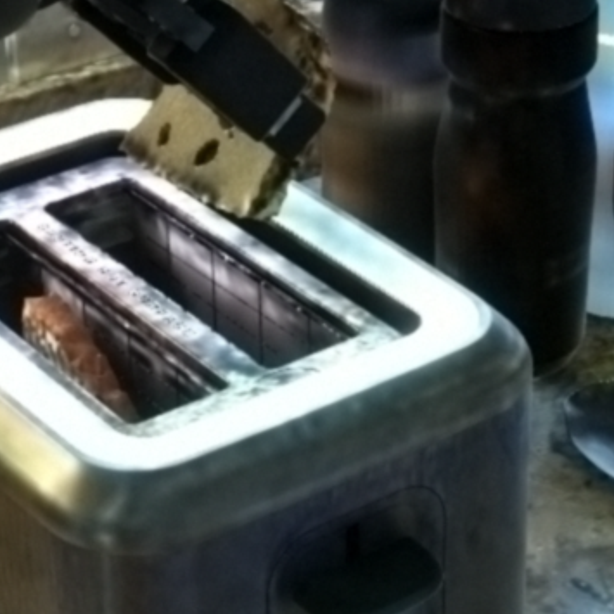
What's the as-the-crow-flies distance from the black bottle at (x=542, y=213) to point (x=227, y=431)?
370 mm
For this image, is the black bottle at (x=542, y=213) less than 1600 mm away from the camera? Yes or no?
yes
Would you say point (x=284, y=391) lies more than 600 mm from where the camera is? Yes or no?
yes
Is the distance from the camera to point (x=227, y=431) smaller than the distance from the camera to point (x=31, y=26)? Yes or no?
yes
What's the range from the camera to point (x=137, y=476)?
704 mm
Let me know whether point (x=109, y=303) is farther from the camera than 1900 mm. Yes or no?
no
distance from point (x=284, y=391) to point (x=109, y=303)?
108 mm
Estimate the distance between the camera and point (x=322, y=118).
797 mm
